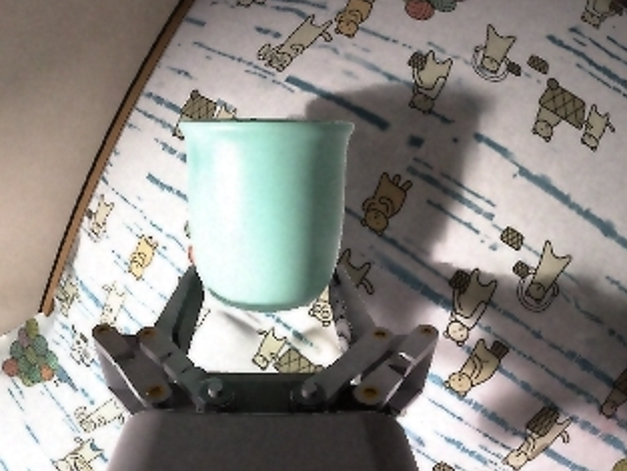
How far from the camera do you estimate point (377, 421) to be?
97mm

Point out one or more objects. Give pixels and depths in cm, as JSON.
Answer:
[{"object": "green mug", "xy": [279, 265], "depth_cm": 16.4}]

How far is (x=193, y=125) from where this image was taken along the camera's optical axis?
15.1 centimetres

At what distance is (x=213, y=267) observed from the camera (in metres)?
0.171

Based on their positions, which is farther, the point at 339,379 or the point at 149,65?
the point at 149,65

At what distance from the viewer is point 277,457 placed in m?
0.083

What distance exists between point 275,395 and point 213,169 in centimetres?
9.4

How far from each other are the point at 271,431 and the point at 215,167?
10.6 cm

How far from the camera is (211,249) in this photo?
168 mm

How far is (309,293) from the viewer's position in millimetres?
180

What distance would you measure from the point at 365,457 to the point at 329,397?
2.9 centimetres

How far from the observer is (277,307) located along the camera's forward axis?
0.579ft

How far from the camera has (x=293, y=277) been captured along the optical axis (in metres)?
0.169

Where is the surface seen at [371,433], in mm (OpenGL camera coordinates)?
(16, -52, -92)

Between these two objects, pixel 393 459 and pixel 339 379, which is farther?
pixel 339 379

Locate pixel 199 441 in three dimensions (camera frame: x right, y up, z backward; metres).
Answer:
(-0.028, -0.053, -0.085)

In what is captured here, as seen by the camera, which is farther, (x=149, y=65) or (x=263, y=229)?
(x=149, y=65)

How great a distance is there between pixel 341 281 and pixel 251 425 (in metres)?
0.109
